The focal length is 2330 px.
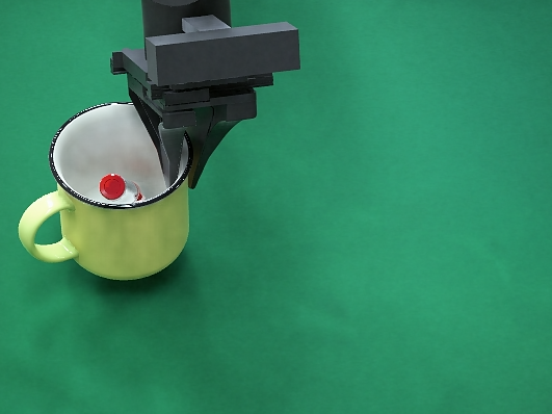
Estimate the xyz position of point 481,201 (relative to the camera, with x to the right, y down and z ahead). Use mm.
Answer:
(148, -4, 1678)

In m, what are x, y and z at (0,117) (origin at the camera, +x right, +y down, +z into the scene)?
(-0.204, -0.066, 1.727)

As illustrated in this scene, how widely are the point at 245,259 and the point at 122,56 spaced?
187 millimetres

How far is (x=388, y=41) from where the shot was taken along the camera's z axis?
70.79 inches

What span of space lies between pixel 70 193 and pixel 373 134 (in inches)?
11.44

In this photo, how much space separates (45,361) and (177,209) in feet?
0.442

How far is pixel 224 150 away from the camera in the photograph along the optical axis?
67.26 inches

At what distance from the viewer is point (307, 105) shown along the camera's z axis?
5.724ft

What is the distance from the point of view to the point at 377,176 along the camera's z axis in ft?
5.556

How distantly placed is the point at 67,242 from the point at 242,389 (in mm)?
156

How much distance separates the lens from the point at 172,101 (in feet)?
4.798

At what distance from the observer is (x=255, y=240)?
1645 millimetres

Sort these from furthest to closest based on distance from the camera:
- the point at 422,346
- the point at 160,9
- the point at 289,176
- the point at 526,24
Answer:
the point at 526,24
the point at 289,176
the point at 422,346
the point at 160,9

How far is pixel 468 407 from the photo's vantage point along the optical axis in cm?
154.3

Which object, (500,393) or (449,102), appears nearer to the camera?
(500,393)

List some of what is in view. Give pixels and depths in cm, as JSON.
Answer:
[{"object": "marker", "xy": [111, 185], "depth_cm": 149.7}]

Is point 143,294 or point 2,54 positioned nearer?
point 143,294

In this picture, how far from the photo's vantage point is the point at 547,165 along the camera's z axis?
170.6 cm
